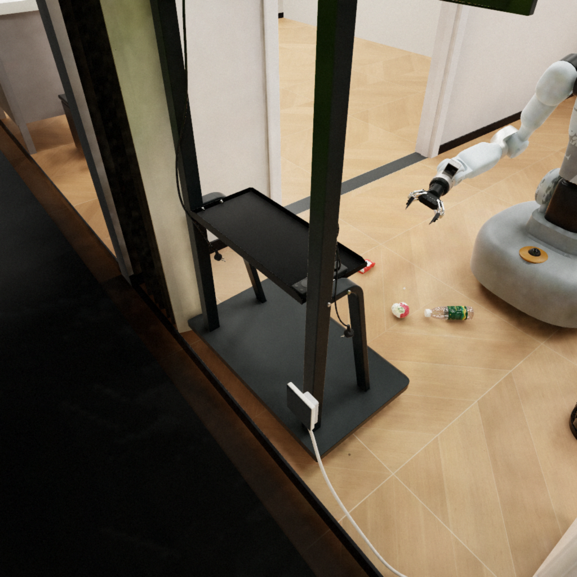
Relative to the camera, the clear plastic bottle located at [457, 310] sits at a depth of 1.76 metres.
The estimated depth of the spot at pixel [197, 23] from the camera is 1.56 metres.
Comparing how far the tv stand located at [266, 325] and the spot at pixel [544, 558] are from the camera, the nearer is the spot at pixel [544, 558].
The spot at pixel [573, 316] has a depth from the camera of 1.63 metres.
In this photo, of the spot at pixel [329, 125] and the spot at pixel [525, 216], the one closer to the camera is the spot at pixel [329, 125].
As the crow flies, the tv stand located at [266, 325] to the spot at pixel [525, 216] is 1.13 metres.
